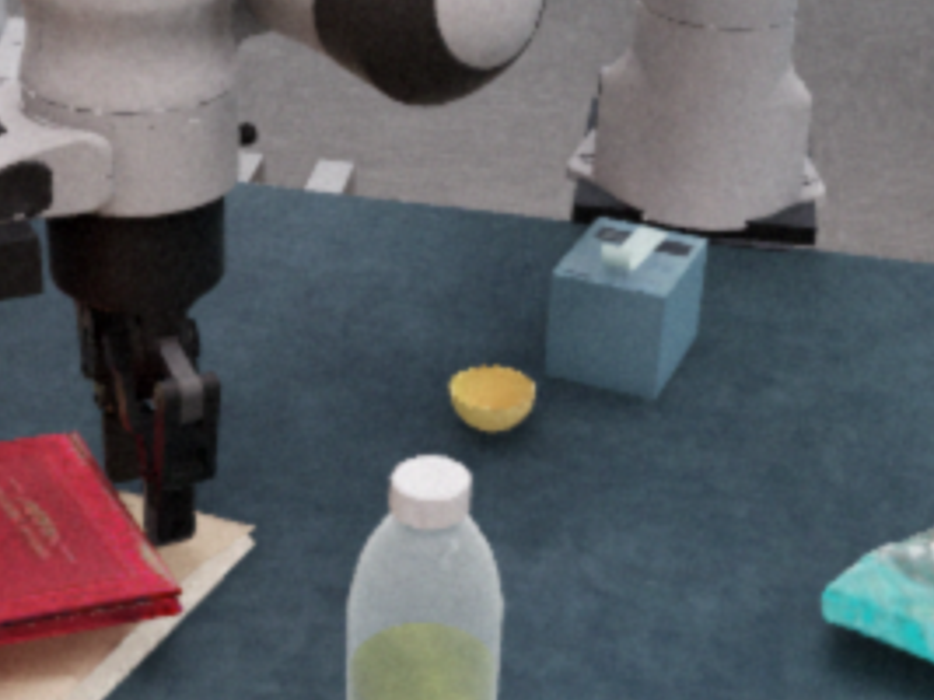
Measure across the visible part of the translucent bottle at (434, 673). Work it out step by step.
Real size ≈ 5.9 cm
Endpoints: (346, 673), (496, 673)
Size in pixels = 496 − 346 = 150 px
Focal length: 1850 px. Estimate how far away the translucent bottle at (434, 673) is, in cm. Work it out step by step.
Depth = focal length × real size ÷ size in pixels = 1850 × 5.9 ÷ 150 = 72.8 cm
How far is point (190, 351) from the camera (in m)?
0.804
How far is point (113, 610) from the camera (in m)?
0.802
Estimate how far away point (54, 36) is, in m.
0.734
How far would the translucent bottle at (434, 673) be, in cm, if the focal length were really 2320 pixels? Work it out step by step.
Depth = focal length × real size ÷ size in pixels = 2320 × 5.9 ÷ 150 = 91.3 cm
